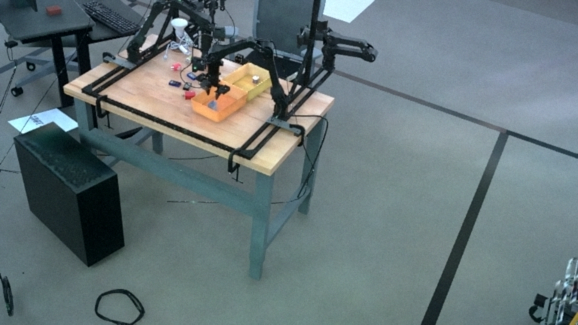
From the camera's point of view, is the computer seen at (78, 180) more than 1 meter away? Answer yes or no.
Yes.

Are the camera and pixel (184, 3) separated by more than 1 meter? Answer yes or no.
Yes.

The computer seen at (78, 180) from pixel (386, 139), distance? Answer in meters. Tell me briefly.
Approximately 2.34 meters.

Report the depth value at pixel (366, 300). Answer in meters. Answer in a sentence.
I'd say 3.26 meters.

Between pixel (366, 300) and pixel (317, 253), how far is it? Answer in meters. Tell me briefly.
About 0.41 meters.

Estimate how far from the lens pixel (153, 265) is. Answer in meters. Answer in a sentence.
The camera is 3.30 meters from pixel (153, 265).

